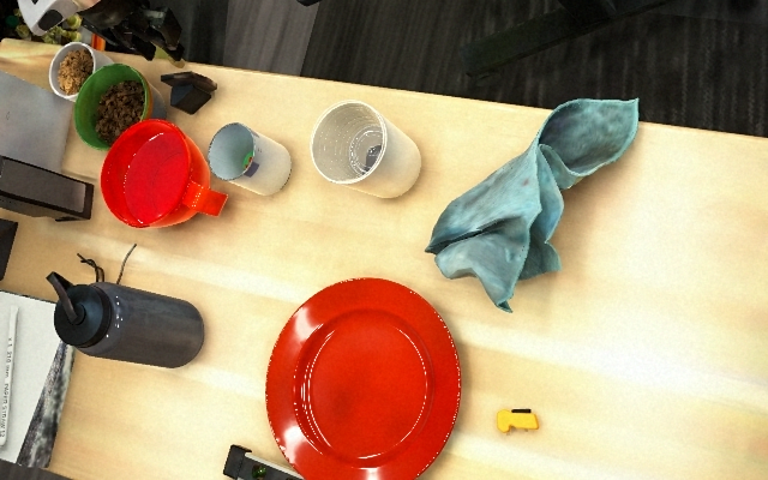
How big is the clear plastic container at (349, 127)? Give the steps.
True size ≈ 9.5 cm
Opposite edges: (347, 99), (347, 182)
Size in the image = 182 - 99 = 83 px
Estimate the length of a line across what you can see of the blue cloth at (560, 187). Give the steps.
True size ≈ 27.0 cm
Opposite edges: (458, 278), (638, 118)
Size in the image = √((638 - 458)² + (278 - 118)²) = 241 px
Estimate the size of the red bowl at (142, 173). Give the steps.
True size ≈ 14.2 cm
Opposite edges: (110, 210), (201, 154)
Size in the image = √((201 - 110)² + (210 - 154)²) = 107 px
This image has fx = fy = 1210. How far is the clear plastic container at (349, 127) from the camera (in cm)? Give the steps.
Depth = focal length × true size / size in the image = 1210 × 9.5 / 83 = 138.5 cm
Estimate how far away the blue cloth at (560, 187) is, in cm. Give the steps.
Depth = focal length × true size / size in the image = 1210 × 27.0 / 241 = 135.6 cm
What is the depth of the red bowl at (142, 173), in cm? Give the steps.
Depth = focal length × true size / size in the image = 1210 × 14.2 / 107 = 160.6 cm
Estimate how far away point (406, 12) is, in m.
2.690
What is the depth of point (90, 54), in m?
1.701
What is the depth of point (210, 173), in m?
1.619
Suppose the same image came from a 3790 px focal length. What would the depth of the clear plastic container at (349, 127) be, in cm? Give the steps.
Depth = focal length × true size / size in the image = 3790 × 9.5 / 83 = 433.8 cm
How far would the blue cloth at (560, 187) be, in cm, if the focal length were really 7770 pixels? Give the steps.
Depth = focal length × true size / size in the image = 7770 × 27.0 / 241 = 870.5 cm
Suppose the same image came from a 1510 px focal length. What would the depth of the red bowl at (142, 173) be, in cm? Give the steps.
Depth = focal length × true size / size in the image = 1510 × 14.2 / 107 = 200.4 cm
